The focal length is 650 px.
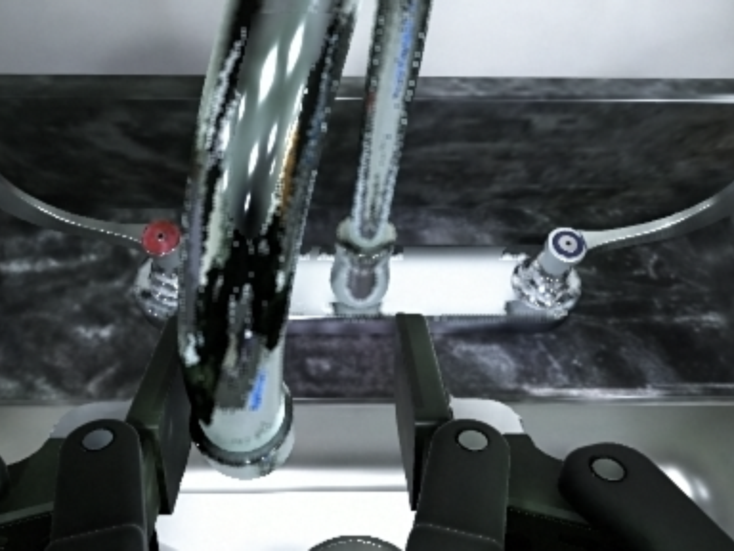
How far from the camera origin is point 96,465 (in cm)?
9.3

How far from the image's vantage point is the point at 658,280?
1.323ft

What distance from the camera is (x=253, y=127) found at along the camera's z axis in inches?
3.19

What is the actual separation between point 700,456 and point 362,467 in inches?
9.51

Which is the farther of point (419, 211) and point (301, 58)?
point (419, 211)

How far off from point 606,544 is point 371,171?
18.4 centimetres

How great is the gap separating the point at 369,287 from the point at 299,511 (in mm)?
208

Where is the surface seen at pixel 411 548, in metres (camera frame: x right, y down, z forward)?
(0.005, 0.033, 0.079)

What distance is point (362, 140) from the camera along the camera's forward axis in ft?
0.813

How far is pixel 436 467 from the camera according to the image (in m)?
0.096

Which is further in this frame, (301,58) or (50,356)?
(50,356)

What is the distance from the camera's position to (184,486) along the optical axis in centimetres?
46.1

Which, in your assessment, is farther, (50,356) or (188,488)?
(188,488)

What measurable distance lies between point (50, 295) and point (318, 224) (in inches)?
6.46

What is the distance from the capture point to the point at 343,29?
84 mm

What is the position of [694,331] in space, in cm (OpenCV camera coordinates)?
(19.0, 3.3, 38.9)

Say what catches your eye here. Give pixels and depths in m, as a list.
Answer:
- faucet spout [249, 167]: 0.082 m

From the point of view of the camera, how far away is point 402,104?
0.735 feet
